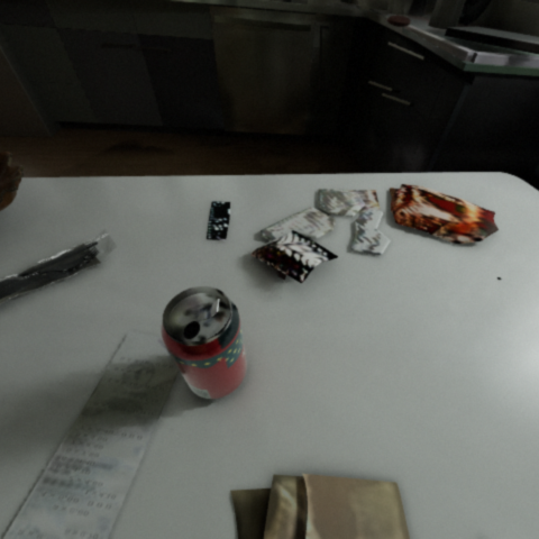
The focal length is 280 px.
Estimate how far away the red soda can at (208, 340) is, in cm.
23.0
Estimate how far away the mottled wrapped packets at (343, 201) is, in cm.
57.4
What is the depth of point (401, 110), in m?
1.338
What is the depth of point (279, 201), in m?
0.550
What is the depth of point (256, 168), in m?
2.055
